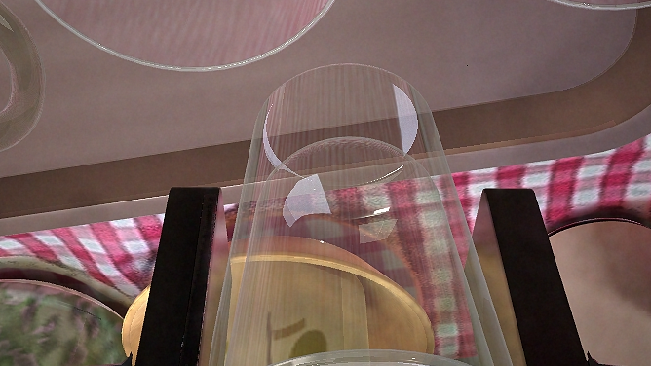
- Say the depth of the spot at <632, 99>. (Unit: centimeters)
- 28.4 cm.
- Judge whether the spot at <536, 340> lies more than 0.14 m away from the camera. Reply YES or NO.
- NO.
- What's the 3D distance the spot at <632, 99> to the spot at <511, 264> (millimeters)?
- 219 mm.
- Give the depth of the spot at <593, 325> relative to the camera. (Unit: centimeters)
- 31.1 cm.
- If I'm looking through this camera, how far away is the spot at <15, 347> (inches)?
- 13.8 in.
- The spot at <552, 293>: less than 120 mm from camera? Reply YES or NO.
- YES.
